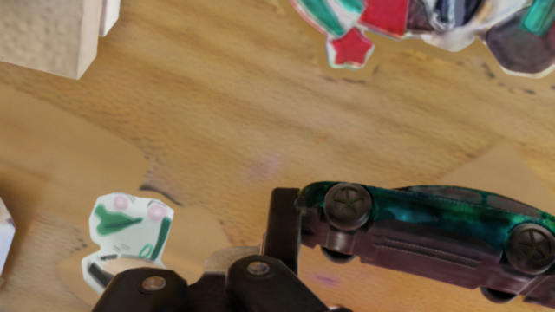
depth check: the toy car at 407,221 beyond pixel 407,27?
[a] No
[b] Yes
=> a
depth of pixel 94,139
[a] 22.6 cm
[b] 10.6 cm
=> a
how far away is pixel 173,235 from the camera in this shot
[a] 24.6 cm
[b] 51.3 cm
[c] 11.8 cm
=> a
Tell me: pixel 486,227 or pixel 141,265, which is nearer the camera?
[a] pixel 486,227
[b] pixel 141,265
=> a
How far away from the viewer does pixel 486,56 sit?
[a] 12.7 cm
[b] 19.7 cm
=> b
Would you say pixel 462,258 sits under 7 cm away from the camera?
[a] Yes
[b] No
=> b
